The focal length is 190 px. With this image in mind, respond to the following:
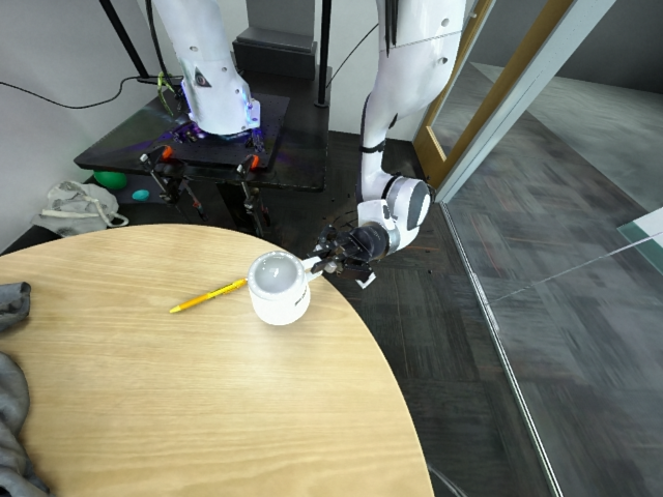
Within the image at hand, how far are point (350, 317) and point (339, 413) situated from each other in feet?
0.47

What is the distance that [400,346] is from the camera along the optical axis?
1052mm

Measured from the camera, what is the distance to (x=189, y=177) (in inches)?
18.76

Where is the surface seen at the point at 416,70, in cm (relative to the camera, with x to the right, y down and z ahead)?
(11.7, -24.4, 26.6)

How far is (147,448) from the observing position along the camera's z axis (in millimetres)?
248

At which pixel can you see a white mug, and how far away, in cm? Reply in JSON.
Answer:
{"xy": [285, 273], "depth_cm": 26.5}

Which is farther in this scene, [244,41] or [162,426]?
[244,41]

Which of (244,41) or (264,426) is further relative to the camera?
(244,41)

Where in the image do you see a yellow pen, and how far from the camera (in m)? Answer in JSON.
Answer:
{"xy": [229, 287], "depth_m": 0.365}

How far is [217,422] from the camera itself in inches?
10.57

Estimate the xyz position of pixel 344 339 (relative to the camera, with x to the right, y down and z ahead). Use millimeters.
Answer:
(23, 163, 348)

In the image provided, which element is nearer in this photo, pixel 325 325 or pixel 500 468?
pixel 325 325

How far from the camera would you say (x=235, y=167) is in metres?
0.50

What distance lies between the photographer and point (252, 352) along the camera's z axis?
1.049 feet

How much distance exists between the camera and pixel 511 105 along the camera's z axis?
113.3cm

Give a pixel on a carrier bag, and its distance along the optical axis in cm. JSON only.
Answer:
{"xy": [94, 210], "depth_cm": 121.0}

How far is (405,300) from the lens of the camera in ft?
3.94

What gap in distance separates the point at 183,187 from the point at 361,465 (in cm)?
187.4

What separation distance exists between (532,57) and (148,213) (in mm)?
2445

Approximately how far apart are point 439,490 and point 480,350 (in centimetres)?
64.3
